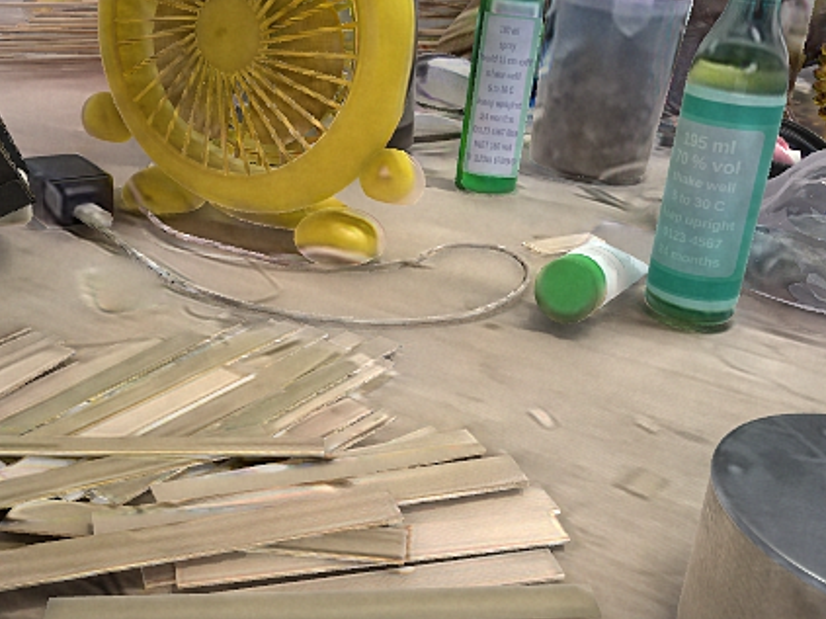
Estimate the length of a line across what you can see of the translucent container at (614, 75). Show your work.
Real size ≈ 9.9 cm
Edge pixels: (539, 75), (667, 90)
Apparent size = √((667 − 539)² + (90 − 75)²) = 129 px
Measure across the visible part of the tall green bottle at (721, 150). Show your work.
Real size ≈ 4.9 cm
Edge pixels: (673, 140), (771, 161)
Apparent size = √((771 − 673)² + (161 − 140)²) = 100 px
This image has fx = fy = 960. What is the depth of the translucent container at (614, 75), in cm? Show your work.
Distance = focal length × real size / apparent size = 960 × 9.9 / 129 = 73.7 cm
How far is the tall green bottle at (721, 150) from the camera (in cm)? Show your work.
Distance = focal length × real size / apparent size = 960 × 4.9 / 100 = 47.0 cm
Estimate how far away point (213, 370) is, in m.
0.40
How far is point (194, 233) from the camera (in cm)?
56.3
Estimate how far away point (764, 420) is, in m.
0.30
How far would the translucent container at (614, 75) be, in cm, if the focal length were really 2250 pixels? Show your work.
Distance = focal length × real size / apparent size = 2250 × 9.9 / 129 = 172.7 cm
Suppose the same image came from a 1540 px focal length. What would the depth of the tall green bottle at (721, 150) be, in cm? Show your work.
Distance = focal length × real size / apparent size = 1540 × 4.9 / 100 = 75.5 cm
